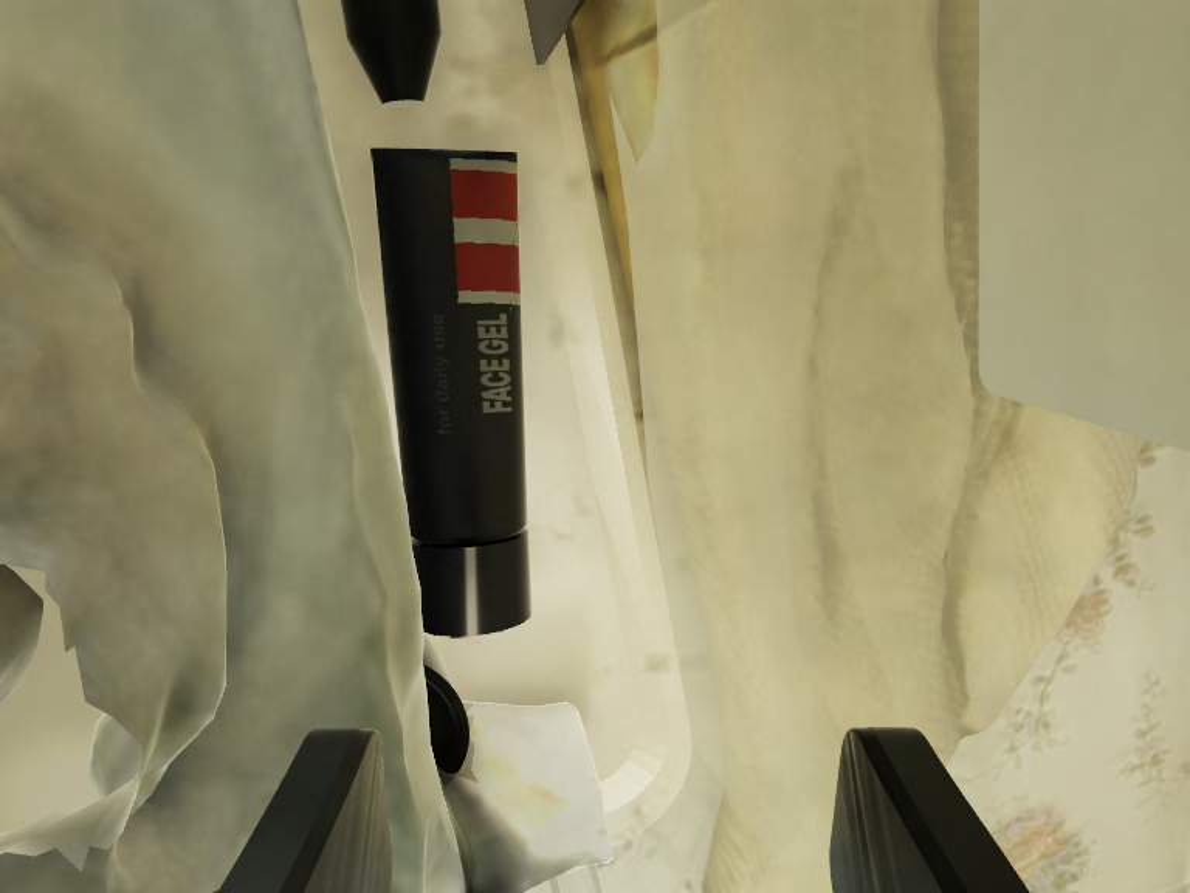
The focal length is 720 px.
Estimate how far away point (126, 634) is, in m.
0.085
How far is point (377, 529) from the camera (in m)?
0.123
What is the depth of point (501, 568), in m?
0.188
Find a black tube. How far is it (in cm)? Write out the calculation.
Position in the image: (462, 267)
Endpoints: (443, 149), (463, 638)
Apparent size = √((463 − 443)² + (638 − 149)²) = 489 px
Actual size ≈ 12.4 cm
Depth = focal length × actual size ÷ apparent size = 720 × 12.4 ÷ 489 = 18.3 cm
